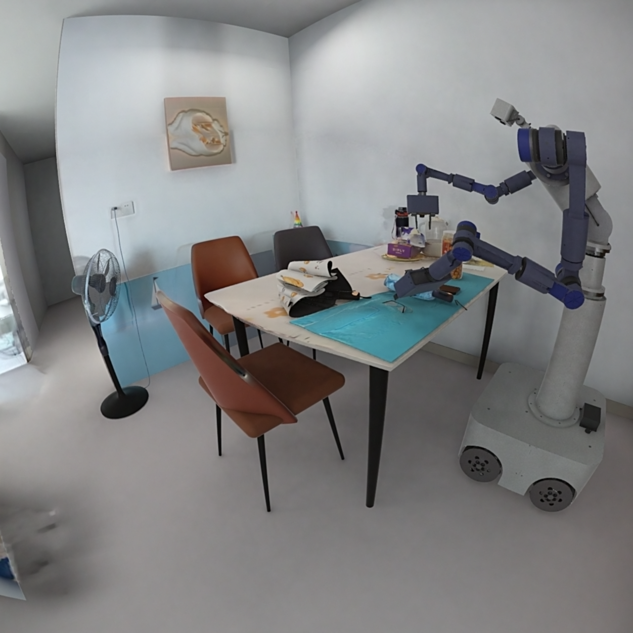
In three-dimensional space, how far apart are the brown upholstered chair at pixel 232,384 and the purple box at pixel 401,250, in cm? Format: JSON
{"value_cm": 113.1}
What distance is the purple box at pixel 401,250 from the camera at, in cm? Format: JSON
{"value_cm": 157.0}
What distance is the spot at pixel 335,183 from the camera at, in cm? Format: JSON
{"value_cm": 230.5}
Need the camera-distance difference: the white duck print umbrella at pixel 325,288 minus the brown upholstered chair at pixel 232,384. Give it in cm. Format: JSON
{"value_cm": 26.3}
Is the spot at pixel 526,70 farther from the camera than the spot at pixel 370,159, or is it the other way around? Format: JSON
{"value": "spot at pixel 370,159"}
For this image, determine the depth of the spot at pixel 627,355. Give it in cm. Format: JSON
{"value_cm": 108.3}
